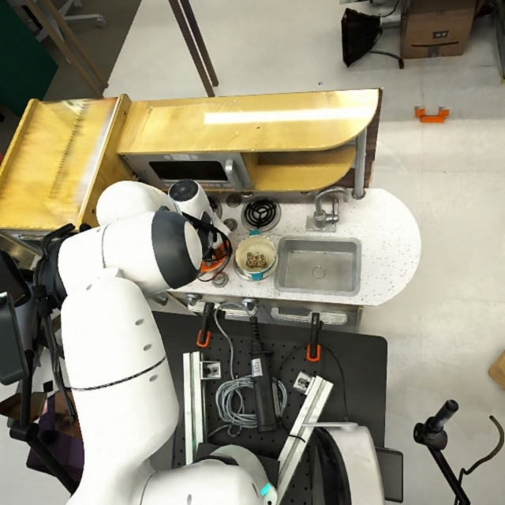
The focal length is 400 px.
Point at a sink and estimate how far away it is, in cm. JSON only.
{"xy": [297, 265], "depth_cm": 128.7}
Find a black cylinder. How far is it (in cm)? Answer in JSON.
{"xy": [269, 412], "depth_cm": 83.1}
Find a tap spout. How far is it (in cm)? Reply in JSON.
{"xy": [318, 211], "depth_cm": 115.6}
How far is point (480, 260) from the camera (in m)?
1.662
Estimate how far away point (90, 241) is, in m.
0.507
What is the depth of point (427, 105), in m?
2.018
